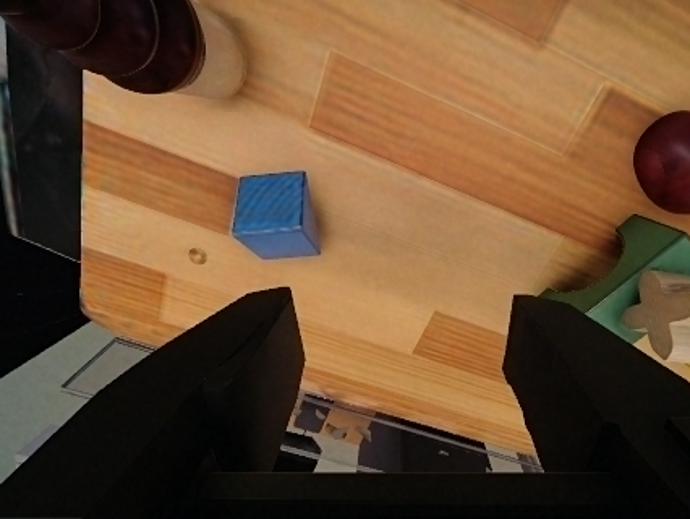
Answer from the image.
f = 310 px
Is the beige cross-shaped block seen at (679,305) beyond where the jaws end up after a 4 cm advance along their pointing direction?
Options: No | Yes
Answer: No
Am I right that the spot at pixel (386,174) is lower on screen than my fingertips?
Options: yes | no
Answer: no
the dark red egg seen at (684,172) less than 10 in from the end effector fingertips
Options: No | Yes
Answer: Yes
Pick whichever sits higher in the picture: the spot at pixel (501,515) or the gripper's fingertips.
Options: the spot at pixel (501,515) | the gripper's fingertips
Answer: the gripper's fingertips
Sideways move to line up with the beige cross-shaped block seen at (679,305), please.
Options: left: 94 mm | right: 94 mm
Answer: right: 94 mm
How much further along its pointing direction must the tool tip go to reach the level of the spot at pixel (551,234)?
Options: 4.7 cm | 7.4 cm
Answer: 7.4 cm
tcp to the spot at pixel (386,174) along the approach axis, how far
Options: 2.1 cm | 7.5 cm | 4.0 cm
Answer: 7.5 cm
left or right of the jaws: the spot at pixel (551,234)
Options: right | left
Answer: right
